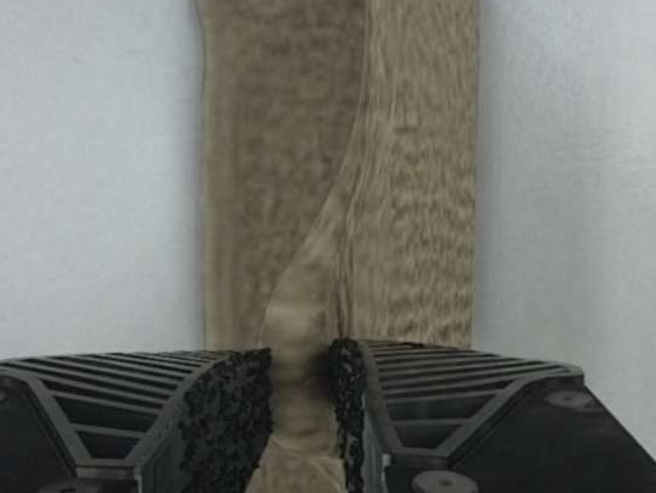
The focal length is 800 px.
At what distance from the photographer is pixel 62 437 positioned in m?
0.074

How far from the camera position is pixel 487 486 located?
0.064m

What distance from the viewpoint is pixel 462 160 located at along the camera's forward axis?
0.682ft

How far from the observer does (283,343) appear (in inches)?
4.94

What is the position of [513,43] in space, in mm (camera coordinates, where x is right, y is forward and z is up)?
(52, 220, 57)

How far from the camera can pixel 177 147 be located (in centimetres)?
22.2

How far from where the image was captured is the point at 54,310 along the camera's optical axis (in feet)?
0.749

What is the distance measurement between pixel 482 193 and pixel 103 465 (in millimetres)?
174

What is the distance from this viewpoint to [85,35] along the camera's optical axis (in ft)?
0.711

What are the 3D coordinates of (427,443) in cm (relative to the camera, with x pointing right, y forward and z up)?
(0.9, 7.5, -1.9)

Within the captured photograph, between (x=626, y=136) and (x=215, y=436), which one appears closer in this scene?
(x=215, y=436)

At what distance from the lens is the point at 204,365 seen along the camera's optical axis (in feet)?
0.317

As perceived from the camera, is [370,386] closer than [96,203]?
Yes

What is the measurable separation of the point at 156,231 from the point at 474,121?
93 mm

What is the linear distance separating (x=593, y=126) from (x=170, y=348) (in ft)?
0.449

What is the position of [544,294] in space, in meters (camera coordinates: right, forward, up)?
(0.063, 0.231, -0.014)

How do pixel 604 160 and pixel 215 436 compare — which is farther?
pixel 604 160

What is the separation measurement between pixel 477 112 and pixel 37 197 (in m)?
0.124

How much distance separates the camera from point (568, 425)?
0.251 ft

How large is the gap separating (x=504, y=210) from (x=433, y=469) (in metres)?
0.168

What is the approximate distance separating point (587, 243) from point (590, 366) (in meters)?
0.037
